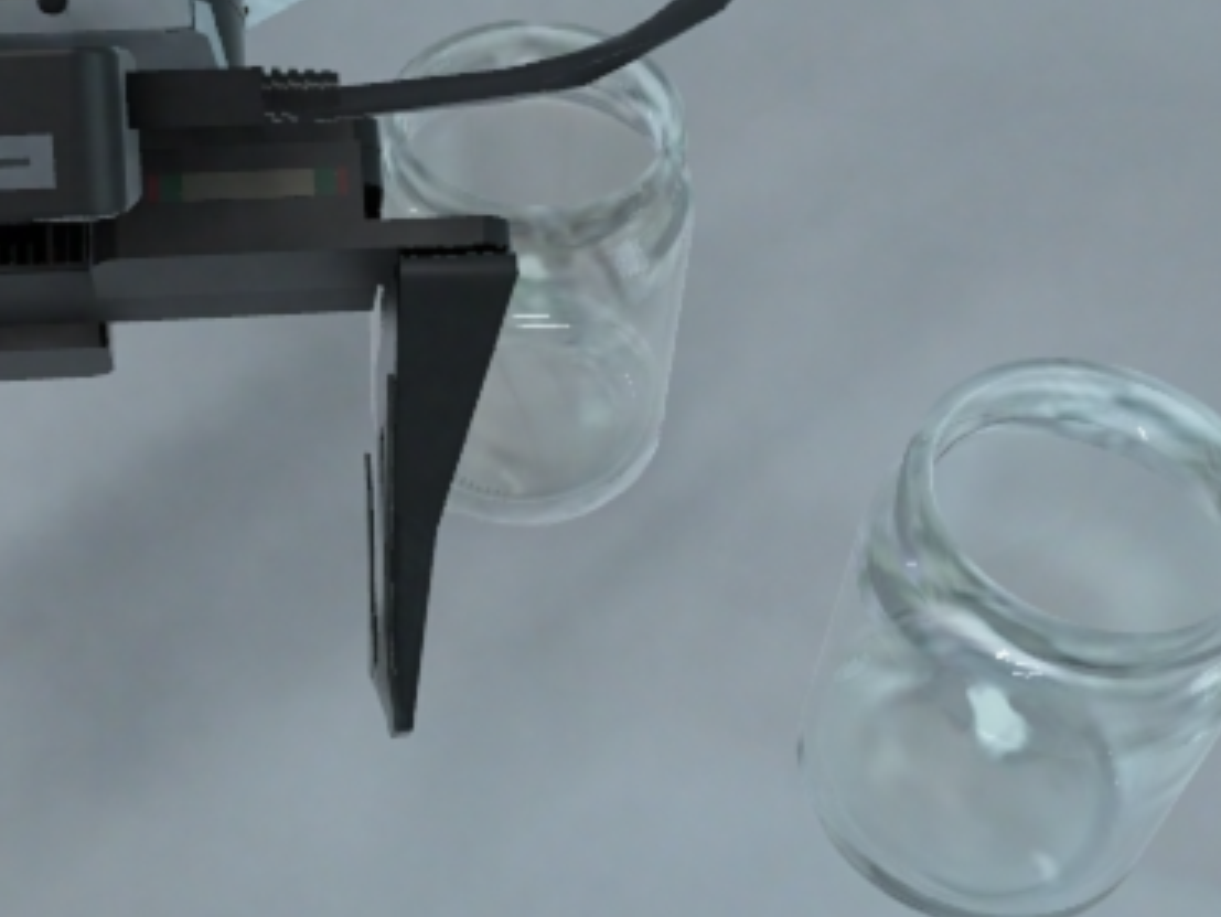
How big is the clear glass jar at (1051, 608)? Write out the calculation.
True span ~ 12.5 cm
Endpoints: (903, 906), (1164, 384)
Span in pixels = sqrt((1164 - 903)**2 + (906 - 384)**2) = 584 px
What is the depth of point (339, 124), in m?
0.309
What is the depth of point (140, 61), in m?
0.292
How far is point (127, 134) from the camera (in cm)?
25.1
